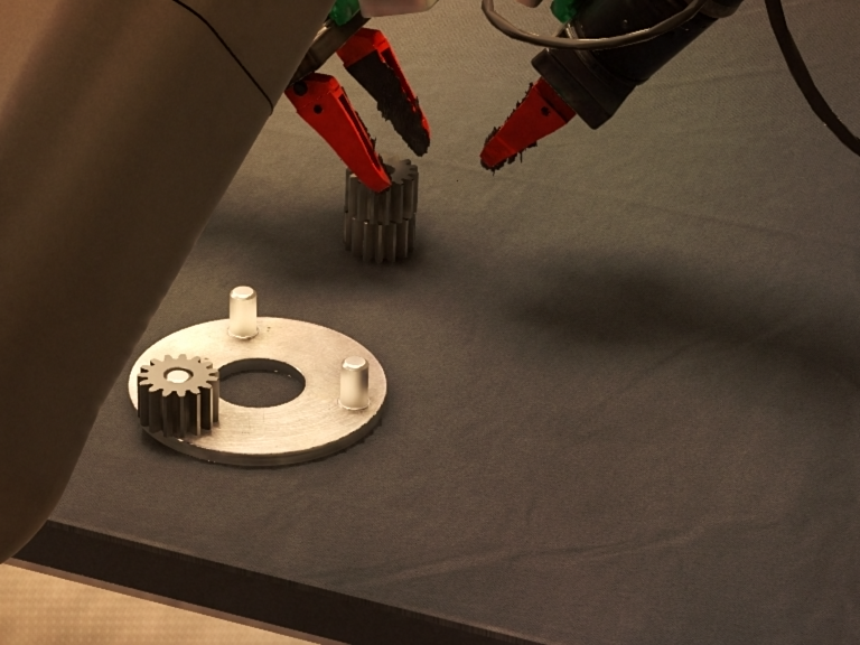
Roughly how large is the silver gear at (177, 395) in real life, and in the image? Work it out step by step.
Real size: about 4.2 cm
Edge pixels: (138, 395), (219, 395)
Size in the image = 219 - 138 = 81 px
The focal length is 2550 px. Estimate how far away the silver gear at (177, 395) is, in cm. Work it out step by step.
Distance = focal length * real size / size in the image = 2550 * 4.2 / 81 = 132.2 cm
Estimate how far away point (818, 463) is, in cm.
133.1
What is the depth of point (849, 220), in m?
1.564
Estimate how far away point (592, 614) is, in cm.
121.1
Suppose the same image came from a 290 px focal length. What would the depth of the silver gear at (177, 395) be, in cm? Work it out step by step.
Distance = focal length * real size / size in the image = 290 * 4.2 / 81 = 15.0 cm
